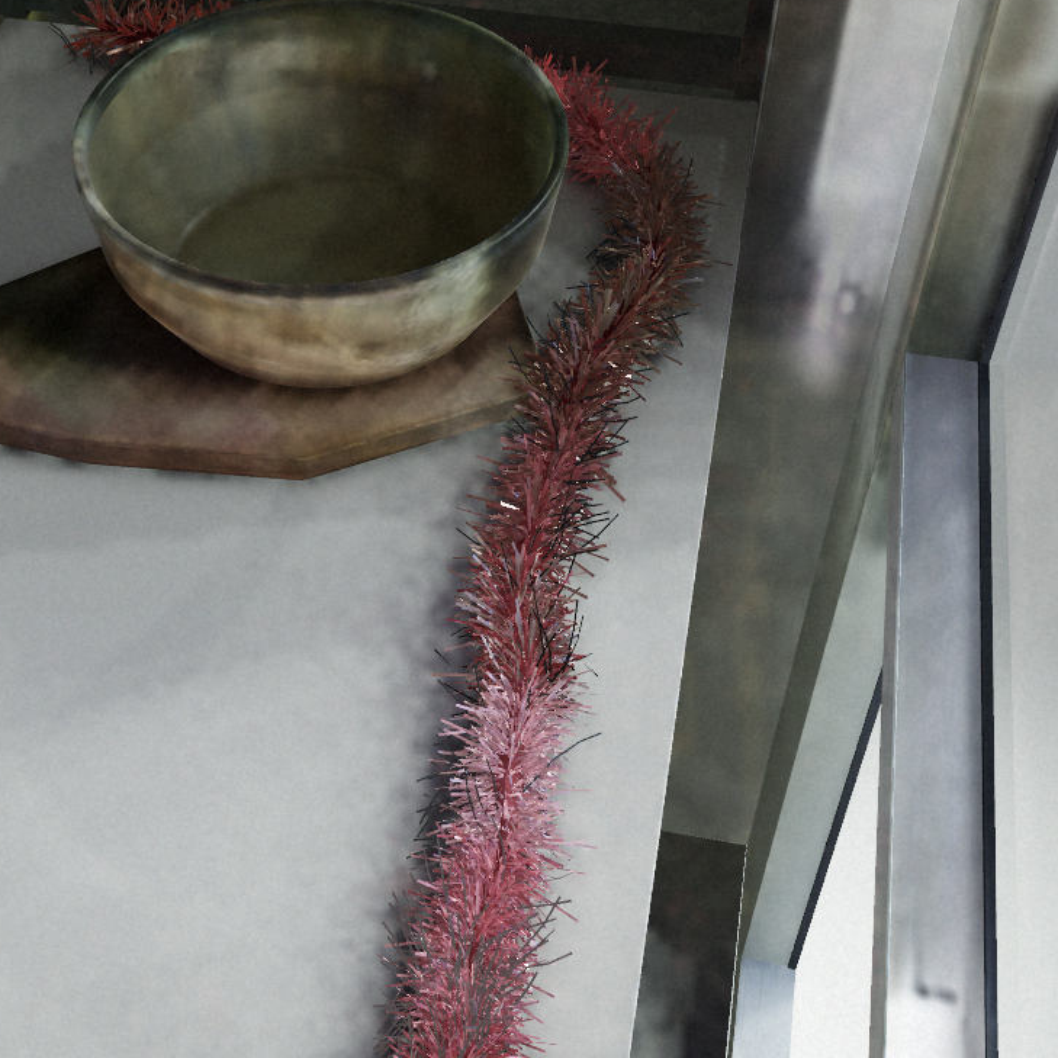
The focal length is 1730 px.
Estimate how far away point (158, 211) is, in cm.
123.5
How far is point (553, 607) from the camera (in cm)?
103.2
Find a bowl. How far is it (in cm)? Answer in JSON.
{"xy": [320, 216], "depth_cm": 127.0}
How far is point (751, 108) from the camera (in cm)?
140.8
